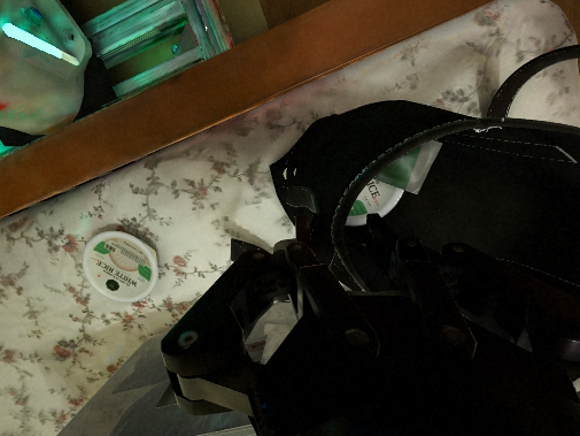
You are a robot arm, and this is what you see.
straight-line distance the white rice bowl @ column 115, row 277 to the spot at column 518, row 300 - 55.7 centimetres.
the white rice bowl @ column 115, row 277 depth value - 47.8 centimetres.
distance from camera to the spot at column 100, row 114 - 31.8 centimetres.
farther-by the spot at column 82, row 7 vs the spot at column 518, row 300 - 25.7 centimetres.
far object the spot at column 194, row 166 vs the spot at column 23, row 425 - The spot at column 23, row 425.
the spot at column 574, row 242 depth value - 30.7 centimetres.
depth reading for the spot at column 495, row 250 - 39.5 centimetres.
